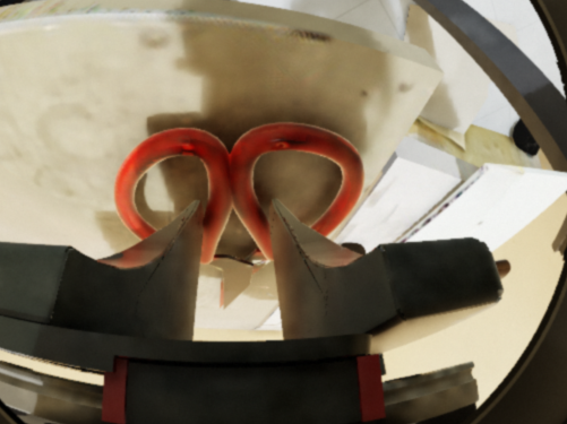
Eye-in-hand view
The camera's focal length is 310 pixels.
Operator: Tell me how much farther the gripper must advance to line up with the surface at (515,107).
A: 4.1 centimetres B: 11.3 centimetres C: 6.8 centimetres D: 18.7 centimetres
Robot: D
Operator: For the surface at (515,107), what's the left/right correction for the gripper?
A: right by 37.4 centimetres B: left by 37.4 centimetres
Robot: A
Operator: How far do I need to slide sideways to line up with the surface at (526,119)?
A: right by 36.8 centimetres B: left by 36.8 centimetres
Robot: A
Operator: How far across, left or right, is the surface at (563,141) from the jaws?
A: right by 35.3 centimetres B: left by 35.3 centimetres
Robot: A
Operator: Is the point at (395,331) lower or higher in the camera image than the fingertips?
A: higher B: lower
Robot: B
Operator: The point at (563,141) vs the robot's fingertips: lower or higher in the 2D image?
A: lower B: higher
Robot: B
